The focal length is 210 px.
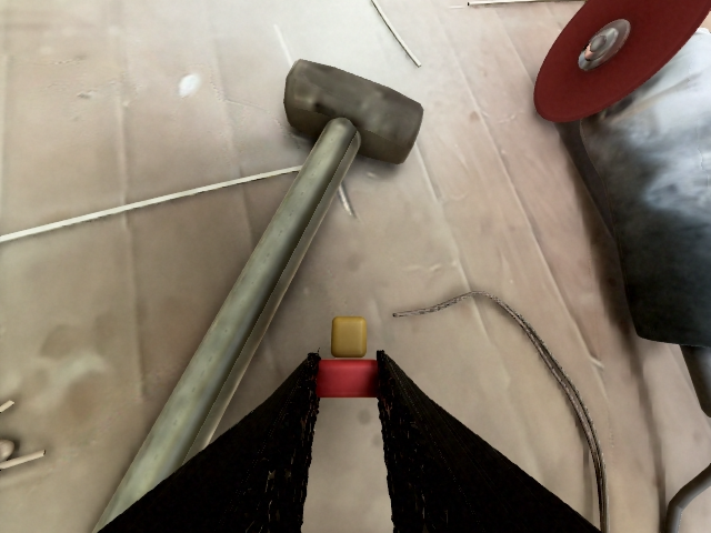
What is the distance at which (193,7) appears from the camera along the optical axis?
0.194 meters

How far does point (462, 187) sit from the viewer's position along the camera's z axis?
0.186 metres

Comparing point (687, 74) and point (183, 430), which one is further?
point (687, 74)

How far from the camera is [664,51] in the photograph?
141 mm

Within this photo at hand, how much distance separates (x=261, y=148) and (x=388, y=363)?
7.21 inches

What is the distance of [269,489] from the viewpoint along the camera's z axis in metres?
0.039

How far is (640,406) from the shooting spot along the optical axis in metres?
0.161

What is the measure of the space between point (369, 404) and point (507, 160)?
238 millimetres

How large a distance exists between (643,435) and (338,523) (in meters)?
0.226

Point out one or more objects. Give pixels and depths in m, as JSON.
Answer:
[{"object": "thin dark twisted wire", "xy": [533, 341], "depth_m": 0.160}, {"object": "white strip", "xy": [121, 209], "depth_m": 0.146}, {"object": "grey cord", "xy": [681, 496], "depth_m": 0.141}, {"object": "sledgehammer", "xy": [369, 106], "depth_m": 0.144}]

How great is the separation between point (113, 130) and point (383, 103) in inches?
7.97

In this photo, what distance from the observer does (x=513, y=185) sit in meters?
0.192

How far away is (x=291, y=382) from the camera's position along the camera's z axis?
0.065 m

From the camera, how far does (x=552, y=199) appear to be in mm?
194

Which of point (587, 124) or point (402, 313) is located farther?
point (587, 124)

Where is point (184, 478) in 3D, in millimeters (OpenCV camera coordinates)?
(-28, 34, 34)

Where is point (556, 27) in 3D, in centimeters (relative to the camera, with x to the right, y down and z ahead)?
(23.5, -28.0, 24.9)

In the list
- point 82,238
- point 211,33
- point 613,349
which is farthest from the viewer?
point 211,33
